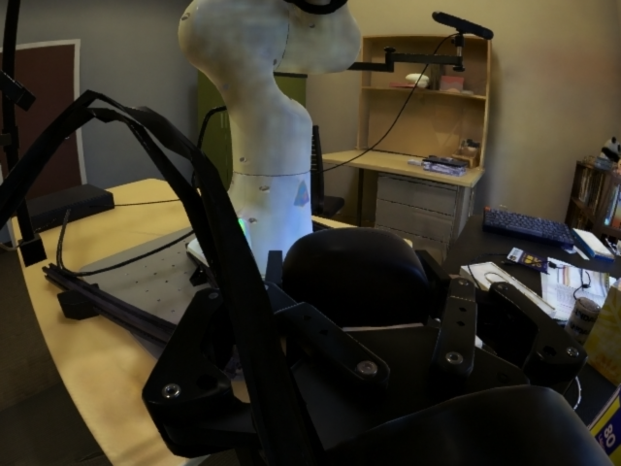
I wonder if the keyboard seen at (535,231) is further away from the camera than the spot at (449,386). Return a boolean.

True

I want to know how far the spot at (326,14) is from the camera. (Unit: m) Digits only.

0.290

If you measured straight from the keyboard seen at (535,231) to the flat box seen at (592,240) with a ruler, what would you get? (Unit: m) Digits only.

0.284

